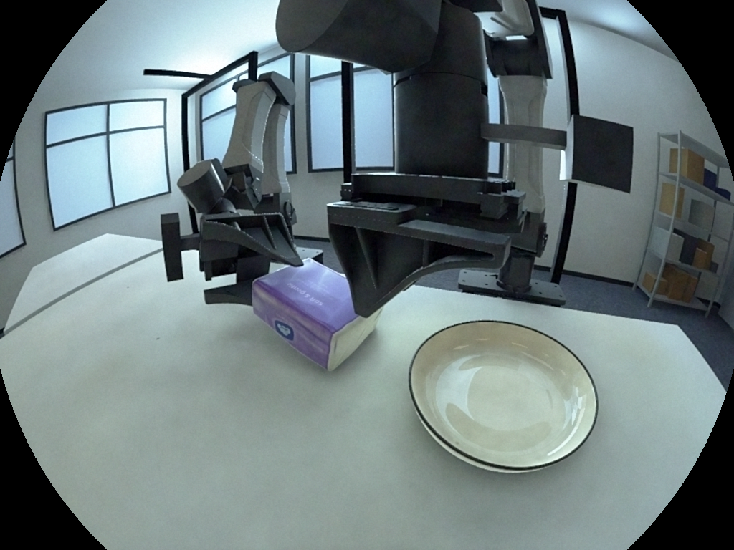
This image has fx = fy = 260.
The depth at the cream plate at pixel (495,365) is 24.0 cm.
Comparing how far the spot at (202,243) and the spot at (451,137) are from the camera, the nearer is the spot at (451,137).
The spot at (285,396) sits 22.2 cm from the camera.
In the comparison between the spot at (252,327) and the spot at (576,365), the closer to the camera is the spot at (576,365).
